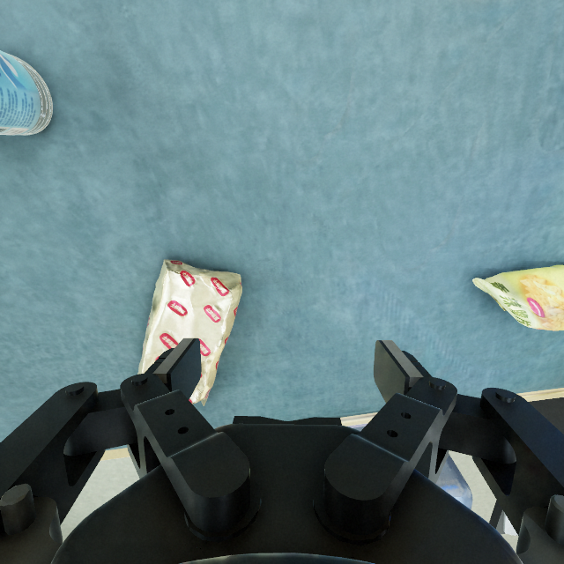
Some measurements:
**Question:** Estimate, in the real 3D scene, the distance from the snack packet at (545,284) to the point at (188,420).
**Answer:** approx. 355 millimetres

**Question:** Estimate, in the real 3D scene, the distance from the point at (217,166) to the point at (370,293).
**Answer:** approx. 197 millimetres

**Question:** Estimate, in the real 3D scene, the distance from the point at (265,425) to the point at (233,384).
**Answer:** approx. 292 millimetres

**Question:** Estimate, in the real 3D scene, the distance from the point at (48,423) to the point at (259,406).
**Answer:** approx. 319 millimetres

